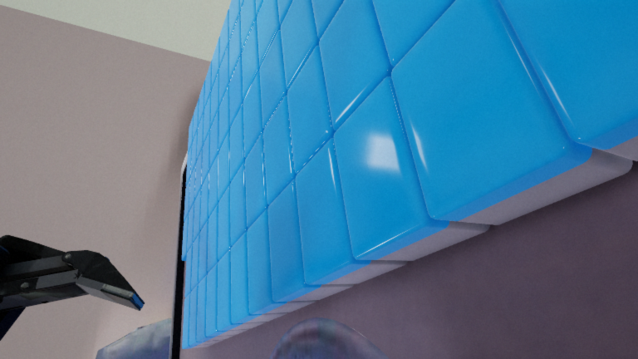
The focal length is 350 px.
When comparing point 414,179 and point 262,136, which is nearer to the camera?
point 414,179

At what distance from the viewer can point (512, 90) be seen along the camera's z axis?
74 mm

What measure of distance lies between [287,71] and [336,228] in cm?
10.2

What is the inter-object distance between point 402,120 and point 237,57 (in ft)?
0.778

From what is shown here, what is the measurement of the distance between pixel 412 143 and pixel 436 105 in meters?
0.012

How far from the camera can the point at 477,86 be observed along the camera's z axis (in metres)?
0.082

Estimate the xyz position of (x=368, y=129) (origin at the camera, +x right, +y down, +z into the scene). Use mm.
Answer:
(17, -17, 119)

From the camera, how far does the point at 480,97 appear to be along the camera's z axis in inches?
3.19

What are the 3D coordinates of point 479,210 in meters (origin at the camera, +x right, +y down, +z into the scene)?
(0.040, 0.008, 0.088)

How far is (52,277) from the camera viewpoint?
22.6 centimetres

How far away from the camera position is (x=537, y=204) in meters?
0.088

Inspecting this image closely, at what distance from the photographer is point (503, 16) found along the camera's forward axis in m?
0.079

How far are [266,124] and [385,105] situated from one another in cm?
11.8

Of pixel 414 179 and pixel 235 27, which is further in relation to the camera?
pixel 235 27

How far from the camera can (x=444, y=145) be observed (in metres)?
0.089

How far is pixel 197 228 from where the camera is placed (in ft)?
1.226

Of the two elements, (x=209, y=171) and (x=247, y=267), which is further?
(x=209, y=171)
